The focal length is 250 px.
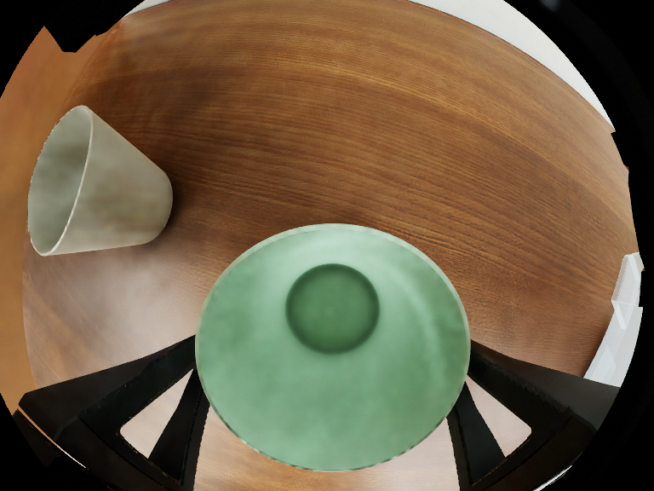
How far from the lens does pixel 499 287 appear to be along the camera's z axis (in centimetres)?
14.0

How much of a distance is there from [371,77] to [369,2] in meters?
0.113

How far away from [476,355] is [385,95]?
164 millimetres

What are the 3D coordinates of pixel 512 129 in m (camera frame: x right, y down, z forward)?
(0.150, -0.094, 0.145)

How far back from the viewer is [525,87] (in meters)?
0.147

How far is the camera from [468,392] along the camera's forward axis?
7.1 cm

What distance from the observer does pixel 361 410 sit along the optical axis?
8.3 centimetres

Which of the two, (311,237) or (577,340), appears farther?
(577,340)

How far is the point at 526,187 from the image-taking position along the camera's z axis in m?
0.143

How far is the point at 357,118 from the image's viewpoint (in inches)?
5.79

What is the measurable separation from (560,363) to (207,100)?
0.376m

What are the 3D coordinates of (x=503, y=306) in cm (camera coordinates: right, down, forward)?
(12.4, 4.3, 13.9)

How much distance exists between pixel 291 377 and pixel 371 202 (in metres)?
0.105

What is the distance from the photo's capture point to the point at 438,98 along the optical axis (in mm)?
147

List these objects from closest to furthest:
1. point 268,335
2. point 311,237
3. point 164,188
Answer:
point 311,237 < point 268,335 < point 164,188

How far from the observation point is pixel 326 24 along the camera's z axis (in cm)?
15.3

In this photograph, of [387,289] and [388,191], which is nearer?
[387,289]
